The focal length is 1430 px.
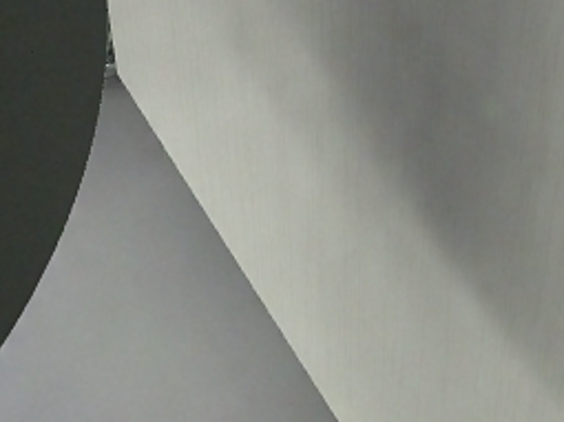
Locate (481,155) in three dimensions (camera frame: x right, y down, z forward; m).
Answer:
(0.061, -0.017, 0.440)

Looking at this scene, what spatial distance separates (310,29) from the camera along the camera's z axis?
53.9 cm

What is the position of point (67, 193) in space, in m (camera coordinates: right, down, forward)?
(-0.062, -0.005, 0.419)

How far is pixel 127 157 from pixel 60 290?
0.11 metres

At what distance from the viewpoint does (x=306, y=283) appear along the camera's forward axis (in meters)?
0.66

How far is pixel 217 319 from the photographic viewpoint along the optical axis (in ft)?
2.62

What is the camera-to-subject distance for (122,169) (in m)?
0.89

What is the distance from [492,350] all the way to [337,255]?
0.432 ft

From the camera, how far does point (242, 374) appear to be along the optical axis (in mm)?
773

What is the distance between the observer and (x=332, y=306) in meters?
0.64

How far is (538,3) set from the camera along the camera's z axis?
37.5 centimetres

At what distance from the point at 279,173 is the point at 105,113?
306 millimetres

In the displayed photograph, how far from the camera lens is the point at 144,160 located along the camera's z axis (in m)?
0.89

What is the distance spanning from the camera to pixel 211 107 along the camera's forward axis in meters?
0.70

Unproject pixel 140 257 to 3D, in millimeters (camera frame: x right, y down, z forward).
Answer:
(-82, 27, 834)
